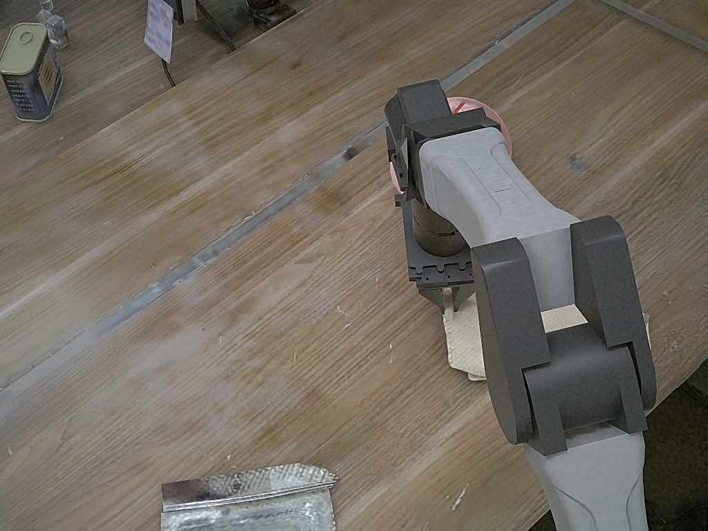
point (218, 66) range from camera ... 137.3 centimetres
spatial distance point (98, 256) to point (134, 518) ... 33.5 centimetres
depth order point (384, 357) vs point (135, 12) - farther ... Point (135, 12)
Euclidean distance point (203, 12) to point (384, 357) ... 65.3 centimetres
